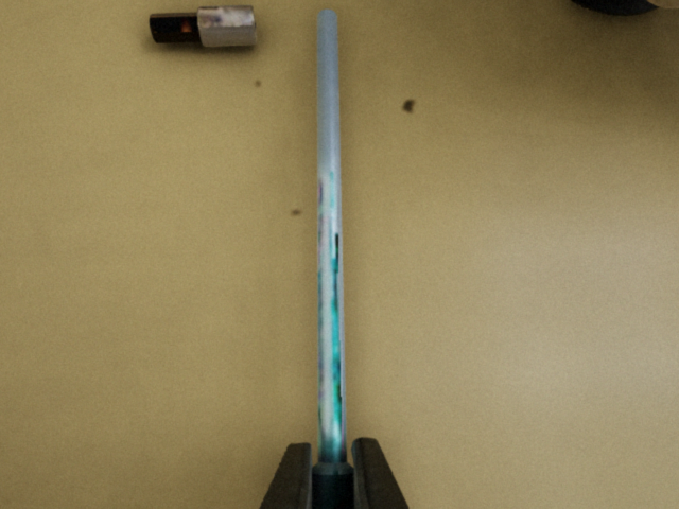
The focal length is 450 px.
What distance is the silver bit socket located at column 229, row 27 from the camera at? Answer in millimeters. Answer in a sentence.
The silver bit socket located at column 229, row 27 sits 149 millimetres from the camera.

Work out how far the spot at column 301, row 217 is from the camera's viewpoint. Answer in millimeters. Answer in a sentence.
As far as I can tell, the spot at column 301, row 217 is 142 millimetres from the camera.

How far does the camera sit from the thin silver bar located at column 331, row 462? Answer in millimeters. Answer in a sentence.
The thin silver bar located at column 331, row 462 has a depth from the camera of 94 millimetres.

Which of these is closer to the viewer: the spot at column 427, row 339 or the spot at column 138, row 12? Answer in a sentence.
Between the spot at column 427, row 339 and the spot at column 138, row 12, the one more in the foreground is the spot at column 427, row 339.

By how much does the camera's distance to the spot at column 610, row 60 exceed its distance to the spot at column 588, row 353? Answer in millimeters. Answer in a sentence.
Relative to the spot at column 588, row 353, the spot at column 610, row 60 is further back by 33 millimetres.

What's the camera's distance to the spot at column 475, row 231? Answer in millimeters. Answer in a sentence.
Along the camera's viewing axis, the spot at column 475, row 231 is 145 millimetres out.

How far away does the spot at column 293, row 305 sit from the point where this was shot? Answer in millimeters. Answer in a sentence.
Seen from the camera, the spot at column 293, row 305 lies at a depth of 134 millimetres.

